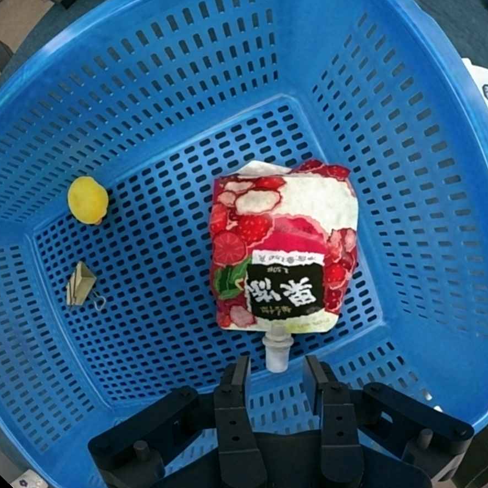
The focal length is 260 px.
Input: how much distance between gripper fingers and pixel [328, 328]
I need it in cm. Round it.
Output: 4
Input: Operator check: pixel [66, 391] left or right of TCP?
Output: left
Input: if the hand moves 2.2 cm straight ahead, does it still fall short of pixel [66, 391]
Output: no
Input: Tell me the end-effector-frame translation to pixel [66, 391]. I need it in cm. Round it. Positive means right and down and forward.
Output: -18, 6, 1
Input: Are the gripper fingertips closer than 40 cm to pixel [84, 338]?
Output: yes
